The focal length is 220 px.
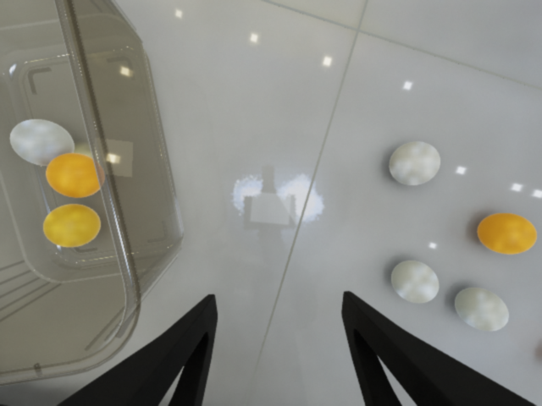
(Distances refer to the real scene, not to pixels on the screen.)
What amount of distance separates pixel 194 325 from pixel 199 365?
0.81 inches

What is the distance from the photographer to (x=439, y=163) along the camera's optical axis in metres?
0.20

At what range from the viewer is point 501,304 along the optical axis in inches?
8.48

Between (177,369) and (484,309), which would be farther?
(484,309)

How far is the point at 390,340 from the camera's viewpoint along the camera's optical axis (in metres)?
0.06

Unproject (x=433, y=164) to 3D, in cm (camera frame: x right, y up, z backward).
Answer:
(13.9, 3.3, -19.3)

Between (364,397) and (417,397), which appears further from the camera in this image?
(364,397)

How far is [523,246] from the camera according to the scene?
0.669ft

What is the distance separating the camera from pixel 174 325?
0.07m

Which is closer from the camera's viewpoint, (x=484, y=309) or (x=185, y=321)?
(x=185, y=321)

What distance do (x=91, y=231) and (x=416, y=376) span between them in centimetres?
25.5

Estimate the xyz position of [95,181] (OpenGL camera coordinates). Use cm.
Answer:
(-15.8, 1.9, -20.2)

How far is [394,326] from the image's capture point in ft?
0.23

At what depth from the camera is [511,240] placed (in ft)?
0.68

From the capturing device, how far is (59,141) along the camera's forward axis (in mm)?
196

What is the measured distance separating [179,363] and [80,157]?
0.21m

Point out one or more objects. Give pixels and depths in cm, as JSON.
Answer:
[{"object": "orange ball", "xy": [499, 231], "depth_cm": 21.1}, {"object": "white ball", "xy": [408, 275], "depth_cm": 21.4}]

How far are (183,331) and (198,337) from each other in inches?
0.50
